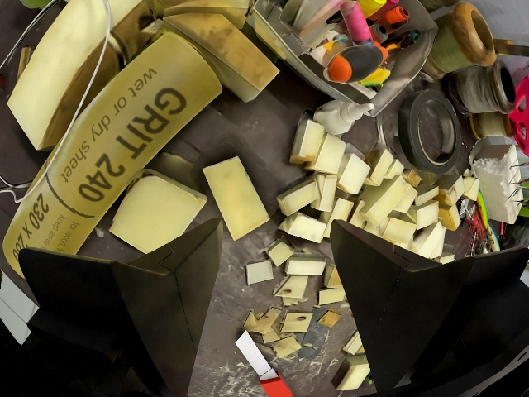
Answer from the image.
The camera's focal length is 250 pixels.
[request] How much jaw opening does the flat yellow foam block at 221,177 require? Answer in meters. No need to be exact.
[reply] about 0.04 m
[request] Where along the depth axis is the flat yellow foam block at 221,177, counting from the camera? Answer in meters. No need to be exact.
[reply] about 0.21 m
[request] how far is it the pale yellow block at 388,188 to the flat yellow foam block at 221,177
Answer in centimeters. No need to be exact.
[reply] about 16 cm
